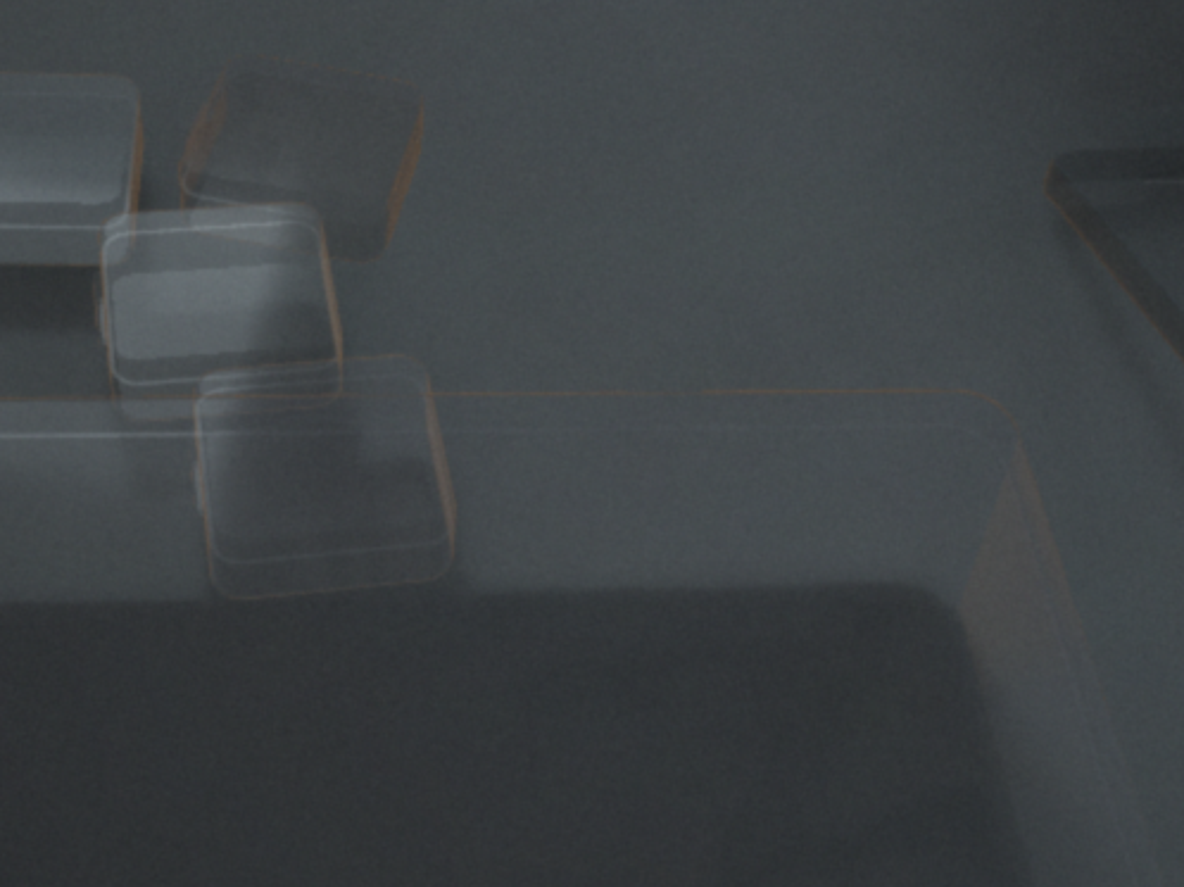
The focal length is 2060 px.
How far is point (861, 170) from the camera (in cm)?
56.6
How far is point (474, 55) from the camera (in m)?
0.58
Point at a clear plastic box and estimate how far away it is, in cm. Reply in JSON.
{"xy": [250, 127], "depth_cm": 52.1}
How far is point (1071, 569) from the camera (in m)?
0.48
